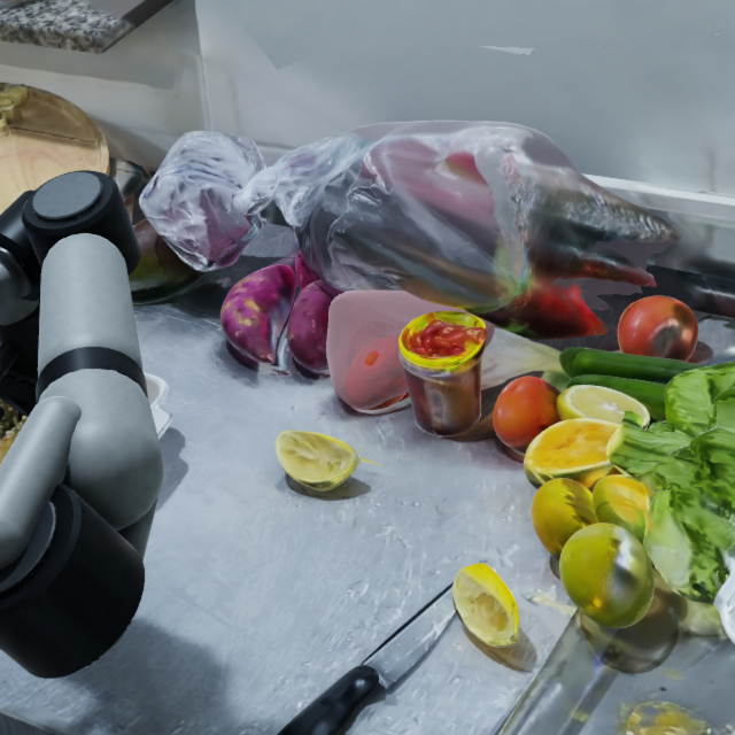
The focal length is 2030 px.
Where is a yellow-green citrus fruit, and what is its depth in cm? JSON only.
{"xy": [598, 589], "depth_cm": 144.1}
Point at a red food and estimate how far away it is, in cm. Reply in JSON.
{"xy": [467, 338], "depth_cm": 167.3}
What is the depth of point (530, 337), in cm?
171.8
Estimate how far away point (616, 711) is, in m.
1.438
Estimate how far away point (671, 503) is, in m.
1.491
